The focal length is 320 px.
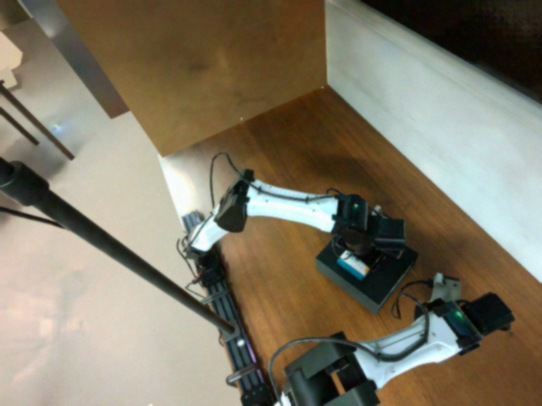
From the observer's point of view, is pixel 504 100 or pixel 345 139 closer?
pixel 504 100

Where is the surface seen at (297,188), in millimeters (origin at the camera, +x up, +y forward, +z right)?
(53, 1133, 95)

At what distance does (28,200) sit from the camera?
314mm

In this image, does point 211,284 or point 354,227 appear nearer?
point 354,227

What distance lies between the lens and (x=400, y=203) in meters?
1.02

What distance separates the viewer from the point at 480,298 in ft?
1.88

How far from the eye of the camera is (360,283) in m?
0.82

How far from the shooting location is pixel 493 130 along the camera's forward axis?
0.74 meters

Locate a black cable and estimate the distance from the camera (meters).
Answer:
(15, 213), 0.294 meters

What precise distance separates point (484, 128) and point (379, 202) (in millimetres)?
365

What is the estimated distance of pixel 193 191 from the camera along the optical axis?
1.21 m

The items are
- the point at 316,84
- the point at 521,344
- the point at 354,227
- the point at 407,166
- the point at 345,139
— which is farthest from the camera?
the point at 316,84

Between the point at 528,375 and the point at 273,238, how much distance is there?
0.71 metres

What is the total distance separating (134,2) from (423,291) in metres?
1.14

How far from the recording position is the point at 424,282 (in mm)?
691

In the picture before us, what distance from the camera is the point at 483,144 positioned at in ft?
2.58

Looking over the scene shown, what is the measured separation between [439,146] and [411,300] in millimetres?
451

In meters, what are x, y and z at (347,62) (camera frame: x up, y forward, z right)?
(0.526, 1.191, 0.286)
